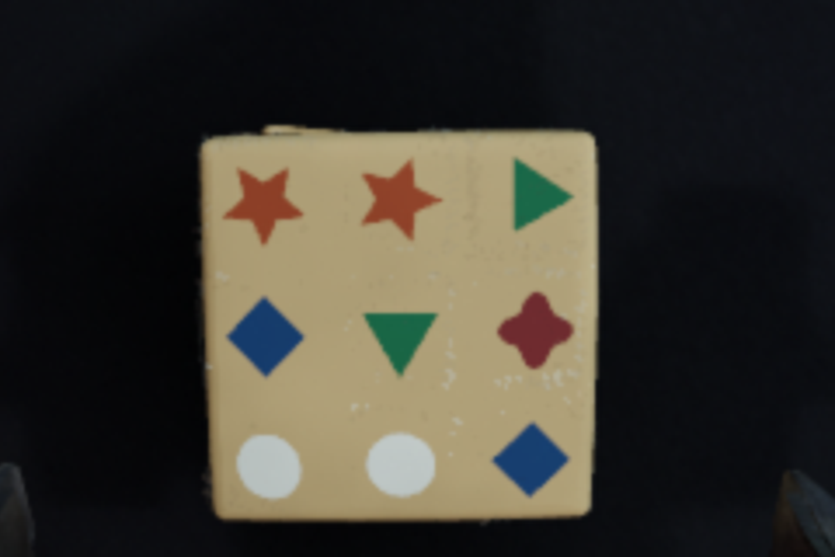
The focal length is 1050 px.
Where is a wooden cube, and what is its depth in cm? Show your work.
Location: (433, 276)
Edge pixels: (199, 325), (594, 325)
Size in the image = 594 − 199 = 395 px
True size ≈ 5.7 cm
Distance = focal length × true size / size in the image = 1050 × 5.7 / 395 = 15.2 cm
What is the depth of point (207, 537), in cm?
21.3
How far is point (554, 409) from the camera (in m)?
0.152
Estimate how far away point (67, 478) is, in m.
0.212
